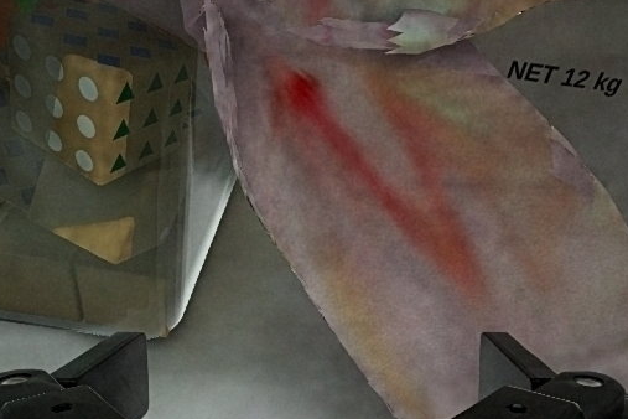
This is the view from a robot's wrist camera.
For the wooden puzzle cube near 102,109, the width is 3 cm.
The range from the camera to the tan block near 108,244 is 28 cm.
